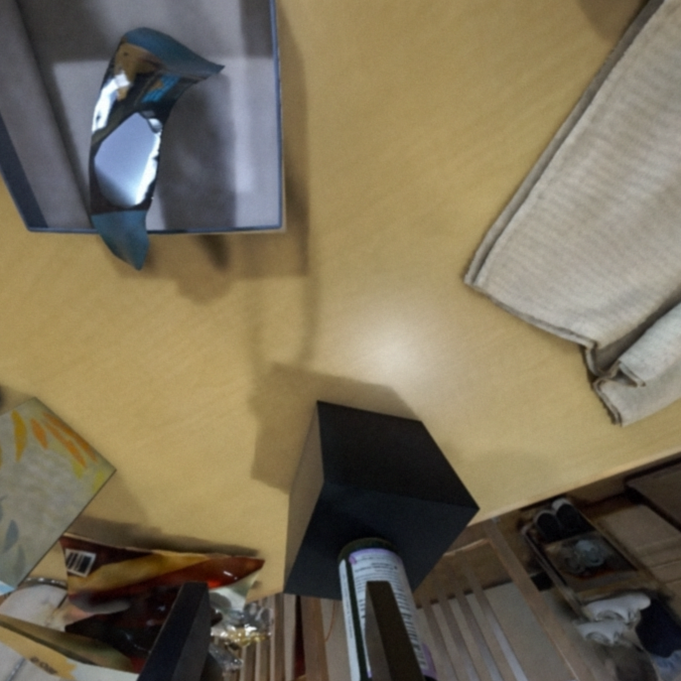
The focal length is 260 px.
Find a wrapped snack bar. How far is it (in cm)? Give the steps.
Location: (142, 52)
Endpoints: (98, 231), (177, 40)
Size in the image = sqrt((177 - 98)**2 + (231 - 40)**2) = 207 px
Actual size ~ 12.4 cm
Depth = focal length * actual size / size in the image = 260 * 12.4 / 207 = 15.6 cm
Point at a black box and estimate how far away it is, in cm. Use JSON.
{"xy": [357, 473], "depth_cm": 19.7}
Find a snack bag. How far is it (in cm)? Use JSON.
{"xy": [128, 639], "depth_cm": 32.8}
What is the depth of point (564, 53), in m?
0.165
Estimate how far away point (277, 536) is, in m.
0.387
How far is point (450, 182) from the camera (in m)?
0.195
